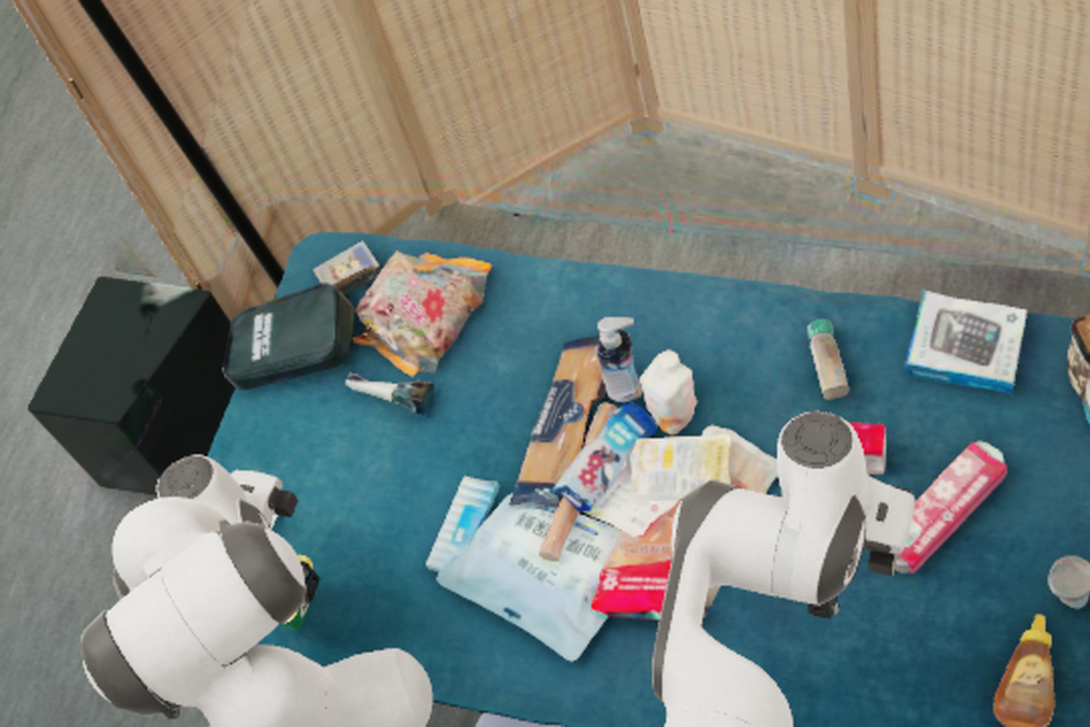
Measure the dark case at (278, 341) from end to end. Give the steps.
Actual size ≈ 19.6 cm
Opposite edges: (224, 360), (352, 316)
Apparent size = √((352 - 224)² + (360 - 316)²) = 135 px
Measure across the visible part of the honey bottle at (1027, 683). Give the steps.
Actual size ≈ 6.3 cm
Opposite edges: (1001, 683), (1053, 683)
Apparent size = 1053 - 1001 = 52 px
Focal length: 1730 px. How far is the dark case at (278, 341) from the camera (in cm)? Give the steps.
Depth = focal length · actual size / apparent size = 1730 · 19.6 / 135 = 251.2 cm
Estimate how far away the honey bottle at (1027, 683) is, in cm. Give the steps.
Depth = focal length · actual size / apparent size = 1730 · 6.3 / 52 = 209.6 cm
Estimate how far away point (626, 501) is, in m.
2.368
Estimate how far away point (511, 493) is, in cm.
241.2
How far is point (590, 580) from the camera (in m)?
2.319
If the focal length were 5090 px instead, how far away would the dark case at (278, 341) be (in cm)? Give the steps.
Depth = focal length · actual size / apparent size = 5090 · 19.6 / 135 = 739.0 cm
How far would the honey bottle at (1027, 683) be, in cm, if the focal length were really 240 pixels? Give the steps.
Depth = focal length · actual size / apparent size = 240 · 6.3 / 52 = 29.1 cm
